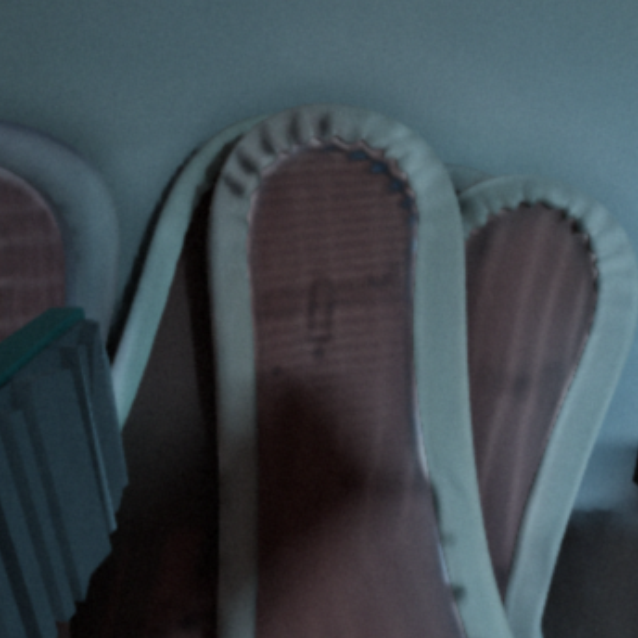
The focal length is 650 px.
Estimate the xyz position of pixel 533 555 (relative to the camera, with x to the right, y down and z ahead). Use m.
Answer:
(0.046, 0.051, 0.136)

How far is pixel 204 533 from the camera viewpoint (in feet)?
0.434

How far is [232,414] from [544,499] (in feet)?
0.231

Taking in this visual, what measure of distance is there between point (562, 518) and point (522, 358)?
0.036 meters

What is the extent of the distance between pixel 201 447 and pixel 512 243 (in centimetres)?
8.4

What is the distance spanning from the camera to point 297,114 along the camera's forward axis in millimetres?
148

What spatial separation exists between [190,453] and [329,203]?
0.203ft

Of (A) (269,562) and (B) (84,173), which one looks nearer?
(A) (269,562)

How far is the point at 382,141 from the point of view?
149 mm

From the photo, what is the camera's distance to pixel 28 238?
141mm

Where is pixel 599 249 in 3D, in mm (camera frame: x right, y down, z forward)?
(64, -15, 152)

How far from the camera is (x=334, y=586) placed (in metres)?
0.121

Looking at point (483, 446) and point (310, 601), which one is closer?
point (310, 601)

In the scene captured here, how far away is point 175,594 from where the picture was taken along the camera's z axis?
12.8cm

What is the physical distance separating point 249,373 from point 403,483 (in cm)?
3.9

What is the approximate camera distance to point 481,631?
0.118 metres

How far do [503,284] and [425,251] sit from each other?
2.2 centimetres

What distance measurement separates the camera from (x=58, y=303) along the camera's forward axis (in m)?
0.139

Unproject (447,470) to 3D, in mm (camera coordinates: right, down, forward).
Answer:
(26, 30, 128)

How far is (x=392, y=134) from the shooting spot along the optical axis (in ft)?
0.492

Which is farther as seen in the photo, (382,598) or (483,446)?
(483,446)
